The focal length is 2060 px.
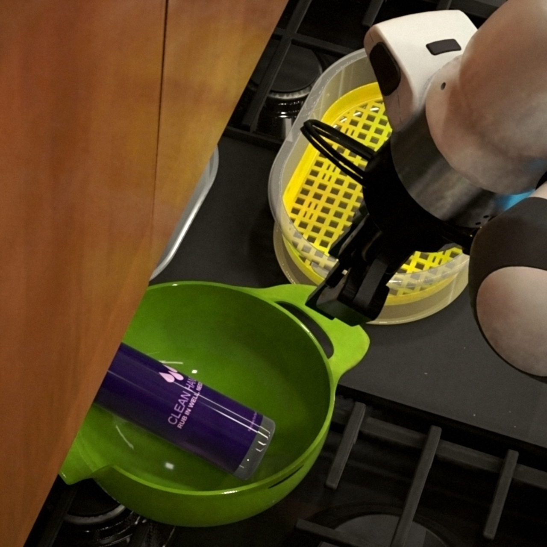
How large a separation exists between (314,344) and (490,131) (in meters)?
0.390

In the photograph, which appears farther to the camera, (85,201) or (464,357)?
(464,357)

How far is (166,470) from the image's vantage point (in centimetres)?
146.5

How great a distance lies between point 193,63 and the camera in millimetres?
1008

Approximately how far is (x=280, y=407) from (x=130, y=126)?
0.600 m

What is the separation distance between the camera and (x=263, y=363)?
4.921 ft

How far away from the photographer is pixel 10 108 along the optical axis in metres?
0.727

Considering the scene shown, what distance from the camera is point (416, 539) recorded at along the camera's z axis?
1.502m

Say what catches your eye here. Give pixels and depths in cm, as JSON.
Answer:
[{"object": "grate", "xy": [285, 39], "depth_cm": 178.0}, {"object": "yellow steamer basket insert", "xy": [295, 189], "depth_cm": 164.3}, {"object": "purple soap bottle", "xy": [208, 437], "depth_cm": 142.8}]

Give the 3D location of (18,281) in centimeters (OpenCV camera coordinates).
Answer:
(-10.0, 0.3, 80.5)

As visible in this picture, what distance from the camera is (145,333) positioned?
4.902ft

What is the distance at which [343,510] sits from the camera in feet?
5.065

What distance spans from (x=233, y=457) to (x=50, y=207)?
0.632 metres

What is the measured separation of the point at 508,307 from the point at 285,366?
0.477 m

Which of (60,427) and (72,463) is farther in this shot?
(72,463)

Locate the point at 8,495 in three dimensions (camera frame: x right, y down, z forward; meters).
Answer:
(-0.115, 0.096, 0.892)

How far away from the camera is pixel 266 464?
1469 millimetres

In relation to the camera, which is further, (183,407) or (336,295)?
(183,407)
